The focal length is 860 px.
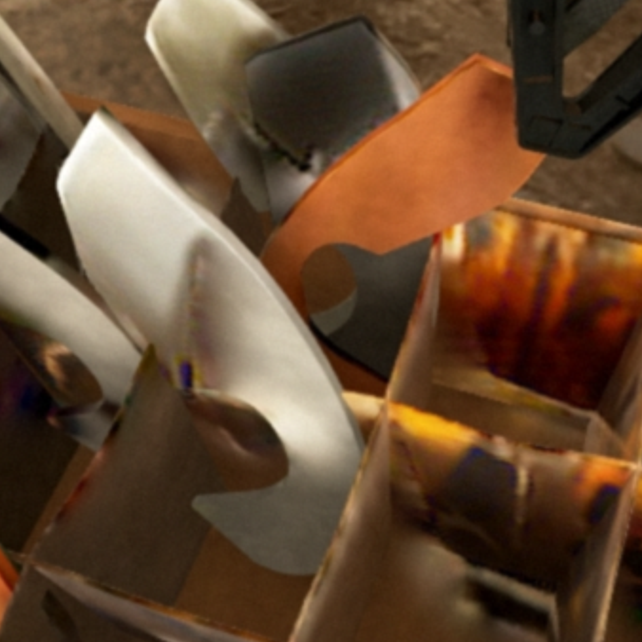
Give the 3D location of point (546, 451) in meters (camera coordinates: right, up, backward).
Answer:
(0.051, -0.029, -0.193)

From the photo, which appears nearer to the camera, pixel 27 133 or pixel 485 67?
pixel 485 67

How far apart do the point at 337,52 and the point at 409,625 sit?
7.03 inches

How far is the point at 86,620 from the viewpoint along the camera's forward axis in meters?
0.221

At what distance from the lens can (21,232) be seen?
0.189m

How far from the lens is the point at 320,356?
0.630 ft

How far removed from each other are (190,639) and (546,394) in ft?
0.475

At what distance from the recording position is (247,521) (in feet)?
0.867

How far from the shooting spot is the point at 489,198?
212 millimetres

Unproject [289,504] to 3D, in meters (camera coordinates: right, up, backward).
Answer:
(-0.008, -0.051, -0.246)

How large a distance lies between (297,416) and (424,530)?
8.2cm

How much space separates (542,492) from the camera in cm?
21.4

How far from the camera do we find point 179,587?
28.2 cm

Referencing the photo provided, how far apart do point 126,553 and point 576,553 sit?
4.90 inches

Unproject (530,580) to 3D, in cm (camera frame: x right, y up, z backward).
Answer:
(6.8, -8.3, -27.7)

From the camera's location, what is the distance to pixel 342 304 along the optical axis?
0.890ft

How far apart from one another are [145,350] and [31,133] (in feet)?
0.269

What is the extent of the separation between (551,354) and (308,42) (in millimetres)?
132

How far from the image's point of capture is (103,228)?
183 mm
